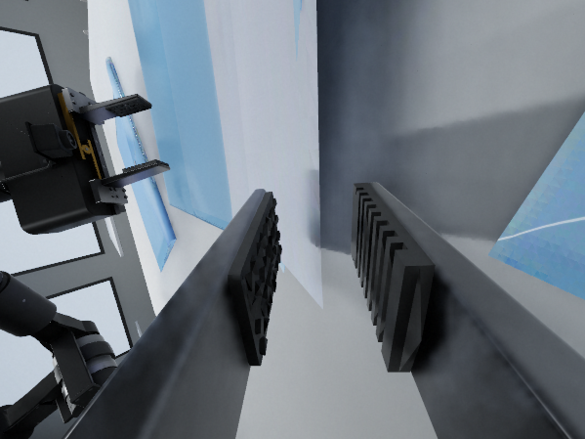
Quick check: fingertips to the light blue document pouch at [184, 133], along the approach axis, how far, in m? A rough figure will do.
0.16 m
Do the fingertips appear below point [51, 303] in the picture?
No
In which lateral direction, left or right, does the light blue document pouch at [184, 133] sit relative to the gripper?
Left
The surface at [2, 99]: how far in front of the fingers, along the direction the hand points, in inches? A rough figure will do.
7 in
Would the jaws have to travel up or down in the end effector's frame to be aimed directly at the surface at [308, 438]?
Down
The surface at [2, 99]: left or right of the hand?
Left
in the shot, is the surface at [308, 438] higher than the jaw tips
No
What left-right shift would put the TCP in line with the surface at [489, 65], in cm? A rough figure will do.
Right by 4 cm
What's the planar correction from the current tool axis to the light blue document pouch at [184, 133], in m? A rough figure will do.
Left by 0.11 m and up by 0.01 m
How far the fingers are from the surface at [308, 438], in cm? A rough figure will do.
19 cm
